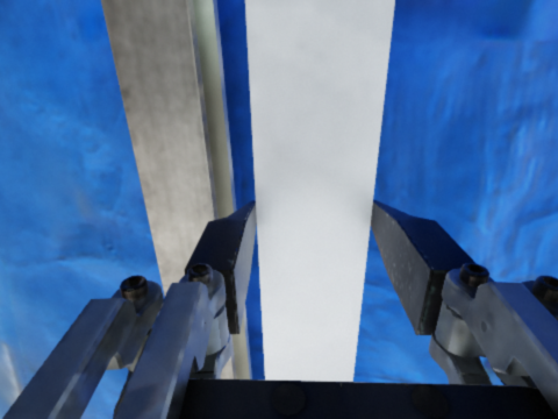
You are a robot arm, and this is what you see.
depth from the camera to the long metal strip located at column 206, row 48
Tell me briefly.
Roughly 15.6 cm.
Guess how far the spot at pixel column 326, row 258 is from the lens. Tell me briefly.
13.5 cm or so.
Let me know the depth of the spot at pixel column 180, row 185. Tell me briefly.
About 17.1 cm from the camera.
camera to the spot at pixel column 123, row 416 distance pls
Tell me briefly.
I'd say 3.6 cm.
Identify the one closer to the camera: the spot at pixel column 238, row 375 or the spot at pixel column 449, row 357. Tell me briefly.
Pretty sure it's the spot at pixel column 449, row 357.
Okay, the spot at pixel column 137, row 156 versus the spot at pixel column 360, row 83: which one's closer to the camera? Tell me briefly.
It's the spot at pixel column 360, row 83.
